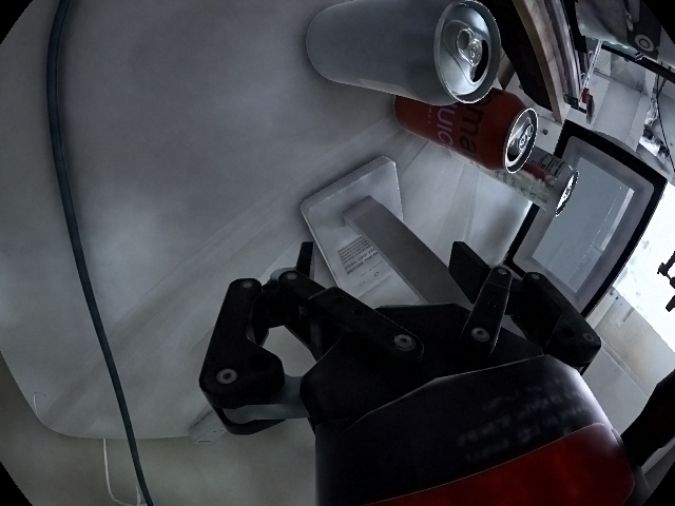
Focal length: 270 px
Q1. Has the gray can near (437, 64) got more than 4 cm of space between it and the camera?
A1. Yes.

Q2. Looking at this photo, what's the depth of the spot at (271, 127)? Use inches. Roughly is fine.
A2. 7 in.

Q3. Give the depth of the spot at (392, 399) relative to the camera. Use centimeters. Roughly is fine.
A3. 6 cm.

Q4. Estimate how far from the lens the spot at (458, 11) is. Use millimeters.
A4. 77 mm.

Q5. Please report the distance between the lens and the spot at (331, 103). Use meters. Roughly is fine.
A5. 0.20 m.

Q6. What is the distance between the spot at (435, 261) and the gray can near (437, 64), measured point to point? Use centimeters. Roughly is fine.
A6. 15 cm.

